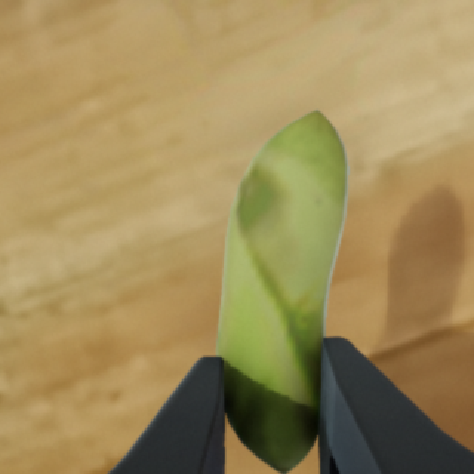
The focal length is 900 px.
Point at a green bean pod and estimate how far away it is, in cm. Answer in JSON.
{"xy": [262, 360], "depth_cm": 10.7}
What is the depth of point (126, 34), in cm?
15.9
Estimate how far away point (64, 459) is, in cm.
18.3
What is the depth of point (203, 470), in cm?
7.7
